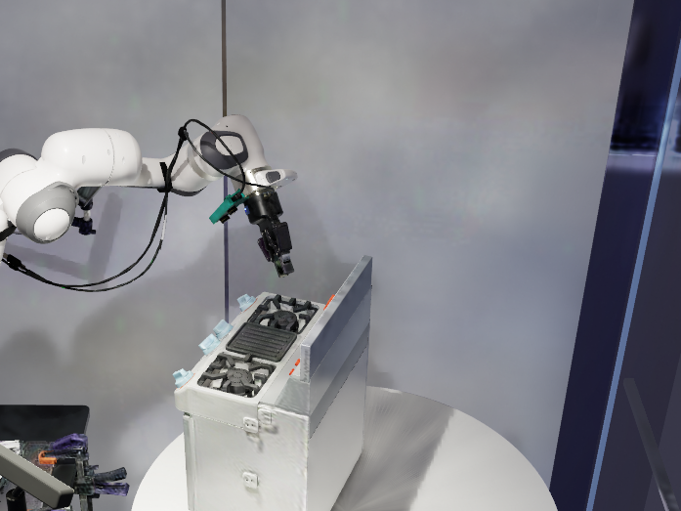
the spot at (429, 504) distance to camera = 8 feet
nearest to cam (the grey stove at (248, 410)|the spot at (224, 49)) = the grey stove at (248, 410)
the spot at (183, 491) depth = 8 feet
